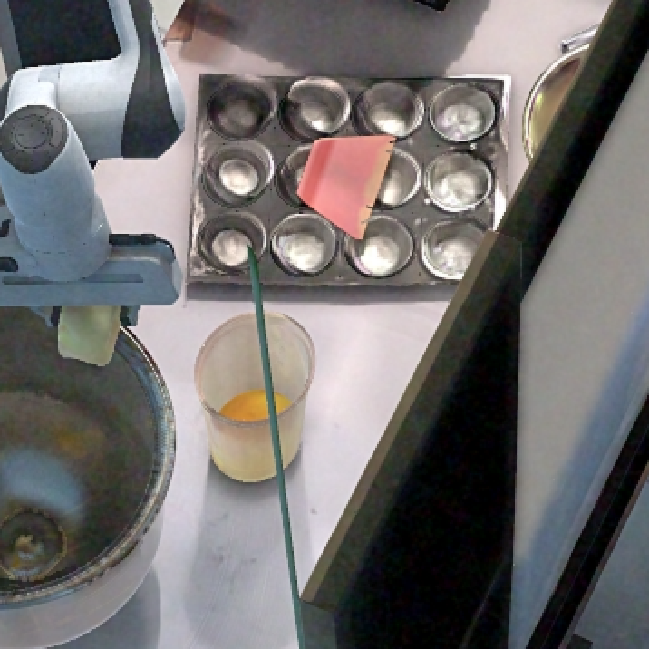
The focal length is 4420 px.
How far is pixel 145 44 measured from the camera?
4.258 metres

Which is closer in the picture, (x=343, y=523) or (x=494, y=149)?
(x=343, y=523)

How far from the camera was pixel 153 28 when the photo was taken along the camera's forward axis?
14.021ft

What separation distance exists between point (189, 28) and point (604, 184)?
1331mm

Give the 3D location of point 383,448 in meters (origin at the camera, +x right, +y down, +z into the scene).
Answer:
(0.044, 0.092, 3.279)

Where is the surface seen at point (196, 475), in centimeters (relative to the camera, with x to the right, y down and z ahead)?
(-13.7, 16.2, 473.2)

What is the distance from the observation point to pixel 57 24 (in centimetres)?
510.8

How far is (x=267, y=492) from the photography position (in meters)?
4.722

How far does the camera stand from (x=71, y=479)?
4719 millimetres

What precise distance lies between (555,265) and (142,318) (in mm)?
1249

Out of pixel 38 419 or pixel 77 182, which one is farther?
pixel 38 419

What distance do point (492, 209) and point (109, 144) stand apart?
26.71 inches

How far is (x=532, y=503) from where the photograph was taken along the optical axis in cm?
406.0

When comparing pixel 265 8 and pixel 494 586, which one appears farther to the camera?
pixel 265 8

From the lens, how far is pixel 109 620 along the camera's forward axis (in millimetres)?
4672

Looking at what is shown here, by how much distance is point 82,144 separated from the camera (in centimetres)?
426.7

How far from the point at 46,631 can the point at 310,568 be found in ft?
1.066
